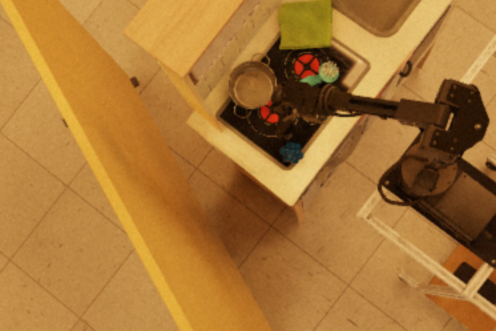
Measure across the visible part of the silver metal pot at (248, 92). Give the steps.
True size: about 9.8 cm
Edge pixels: (231, 98), (272, 71)
Size in the image = sqrt((272 - 231)^2 + (98 - 71)^2) = 49 px
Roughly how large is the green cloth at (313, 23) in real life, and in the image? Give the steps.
True size: about 10.8 cm
Edge pixels: (279, 25), (332, 23)
Size in the image = sqrt((332 - 279)^2 + (25 - 23)^2) = 53 px
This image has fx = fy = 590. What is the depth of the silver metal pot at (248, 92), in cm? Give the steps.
Distance = focal length * true size / size in the image = 590 * 9.8 / 49 = 118.0 cm
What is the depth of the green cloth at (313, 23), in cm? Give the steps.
Distance = focal length * true size / size in the image = 590 * 10.8 / 53 = 120.2 cm
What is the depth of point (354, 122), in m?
1.198
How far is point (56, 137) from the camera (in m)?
1.961
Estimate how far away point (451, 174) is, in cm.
108.8
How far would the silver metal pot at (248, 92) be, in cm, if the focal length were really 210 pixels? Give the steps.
Distance = focal length * true size / size in the image = 210 * 9.8 / 49 = 42.0 cm
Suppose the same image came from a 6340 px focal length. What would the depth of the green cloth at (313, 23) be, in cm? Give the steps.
Distance = focal length * true size / size in the image = 6340 * 10.8 / 53 = 1291.9 cm
